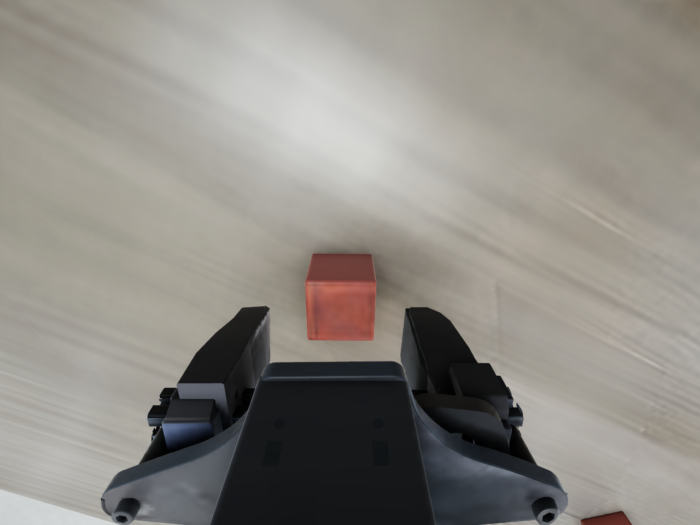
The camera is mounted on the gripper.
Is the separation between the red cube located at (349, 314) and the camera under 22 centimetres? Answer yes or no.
yes
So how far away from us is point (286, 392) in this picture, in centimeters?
~6.3 centimetres
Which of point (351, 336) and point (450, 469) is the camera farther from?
point (351, 336)
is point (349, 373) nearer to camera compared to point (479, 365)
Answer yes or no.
yes
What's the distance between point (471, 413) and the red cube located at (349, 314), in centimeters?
~7.5 centimetres
